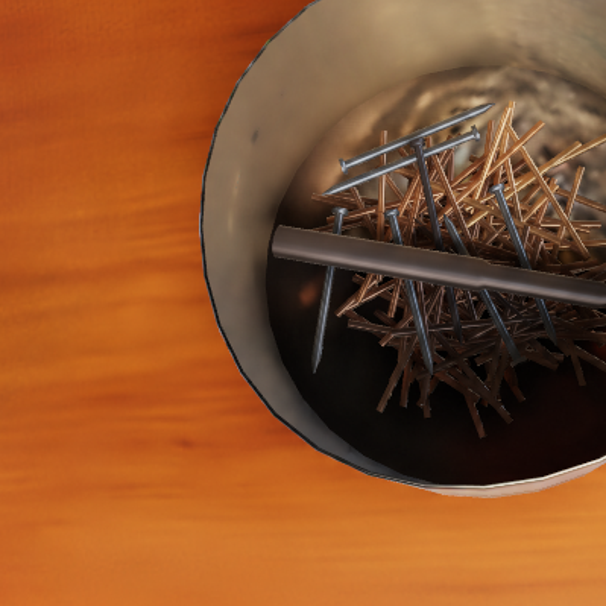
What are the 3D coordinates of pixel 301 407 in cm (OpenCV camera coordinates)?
(0.0, 2.4, 21.7)

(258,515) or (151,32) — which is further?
(151,32)

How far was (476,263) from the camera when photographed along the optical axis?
21.4cm

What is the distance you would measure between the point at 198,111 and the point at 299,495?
0.343ft

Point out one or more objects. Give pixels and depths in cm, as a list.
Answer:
- grey metal punch (467, 272): 21.3 cm
- nail (377, 151): 23.3 cm

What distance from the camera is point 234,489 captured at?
0.766 feet

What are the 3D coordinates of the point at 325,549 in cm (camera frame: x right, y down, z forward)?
(0.5, 5.8, 22.6)

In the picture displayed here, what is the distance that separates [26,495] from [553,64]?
16.9 cm

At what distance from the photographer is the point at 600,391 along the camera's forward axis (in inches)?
8.58

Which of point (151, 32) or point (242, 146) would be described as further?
point (151, 32)

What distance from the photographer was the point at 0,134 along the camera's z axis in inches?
10.60

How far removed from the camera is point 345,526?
0.741 feet

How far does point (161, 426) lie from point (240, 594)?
1.79 inches

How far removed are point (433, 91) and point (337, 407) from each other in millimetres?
83

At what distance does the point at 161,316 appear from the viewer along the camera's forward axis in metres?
0.25

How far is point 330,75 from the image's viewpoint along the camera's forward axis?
22.6 centimetres

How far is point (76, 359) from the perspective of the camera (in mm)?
250

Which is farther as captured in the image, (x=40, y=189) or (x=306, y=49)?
(x=40, y=189)
